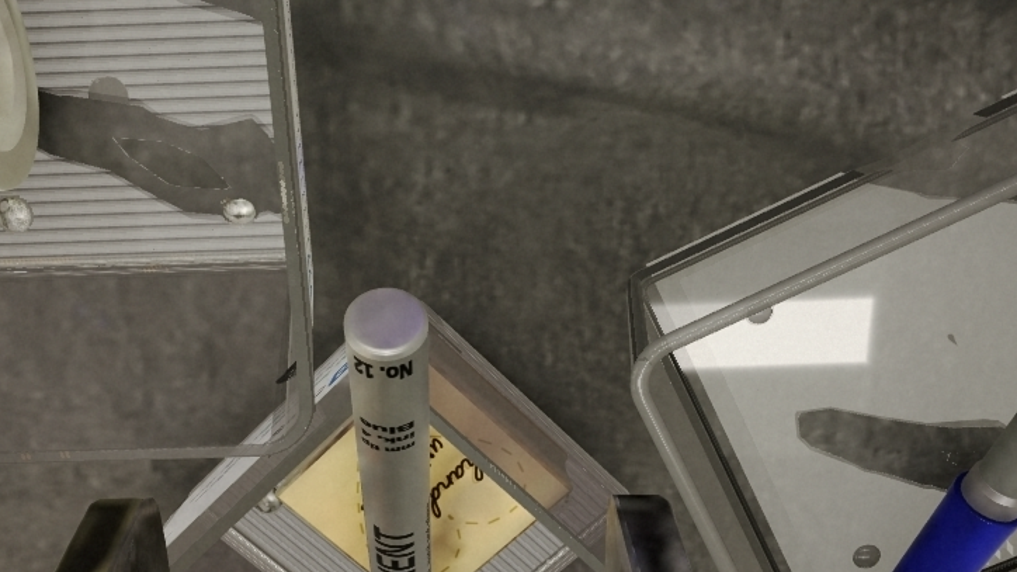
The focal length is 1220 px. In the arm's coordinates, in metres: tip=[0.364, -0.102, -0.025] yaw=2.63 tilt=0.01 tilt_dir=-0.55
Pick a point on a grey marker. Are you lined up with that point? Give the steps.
Grey marker: at (399, 481)
Spot straight below the gripper: (405, 390)
Error right in the picture ~ -0.002 m
Error up in the picture ~ -0.024 m
Picture right, in the arm's axes = (cos(yaw), sin(yaw)) = (cos(2.63), sin(2.63)) = (-0.872, 0.490)
Picture up, in the arm's axes = (-sin(yaw), cos(yaw)) = (-0.490, -0.872)
Move = error right * picture right + error up * picture up = -0.002 * (-0.872, 0.490) + (-0.024) * (-0.490, -0.872) = (0.014, 0.020) m
New position = tip + move = (0.364, -0.102) + (0.014, 0.020) = (0.378, -0.082) m
Distance to move = sqrt(0.014**2 + 0.020**2) = 0.024 m
Lined up (within 0.02 m)? 0.024 >= 0.02, so no
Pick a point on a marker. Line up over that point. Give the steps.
Marker: at (1012, 486)
Spot straight below the gripper: (405, 390)
Error right in the picture ~ 0.130 m
Error up in the picture ~ -0.054 m
Picture right, in the arm's axes = (cos(yaw), sin(yaw)) = (cos(2.63), sin(2.63)) = (-0.872, 0.490)
Picture up, in the arm's axes = (-sin(yaw), cos(yaw)) = (-0.490, -0.872)
Move = error right * picture right + error up * picture up = 0.130 * (-0.872, 0.490) + (-0.054) * (-0.490, -0.872) = (-0.087, 0.111) m
New position = tip + move = (0.364, -0.102) + (-0.087, 0.111) = (0.277, 0.009) m
Distance to move = sqrt((-0.087)**2 + 0.111**2) = 0.141 m
Lined up already (within 0.02 m)? 0.141 >= 0.02, so no
